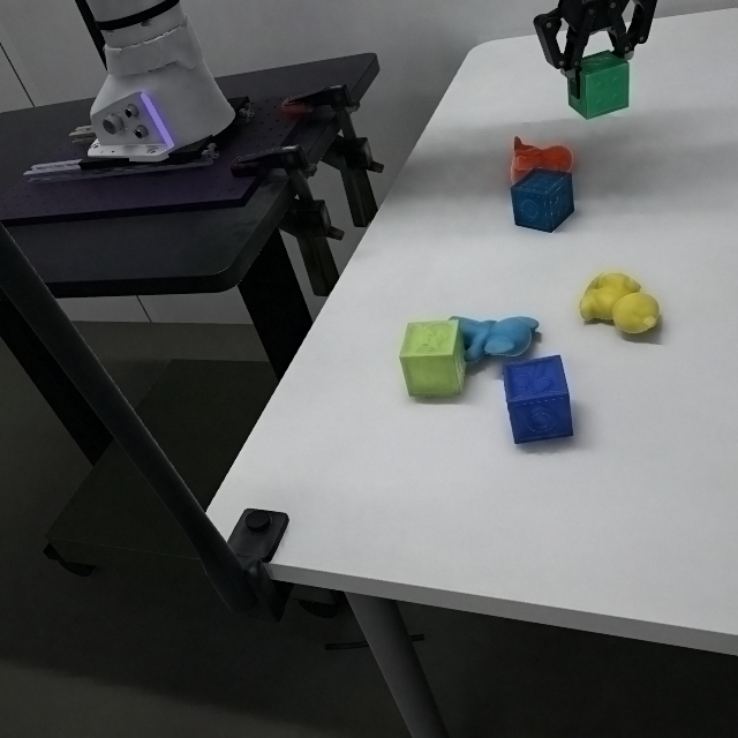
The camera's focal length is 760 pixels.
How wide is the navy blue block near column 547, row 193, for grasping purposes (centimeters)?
7.8 cm
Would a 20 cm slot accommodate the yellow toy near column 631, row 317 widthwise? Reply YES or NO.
YES
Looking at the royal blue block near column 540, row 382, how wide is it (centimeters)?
5.3 cm
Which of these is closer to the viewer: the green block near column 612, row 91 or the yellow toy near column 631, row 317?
The yellow toy
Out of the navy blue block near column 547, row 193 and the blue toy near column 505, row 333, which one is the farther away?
The navy blue block
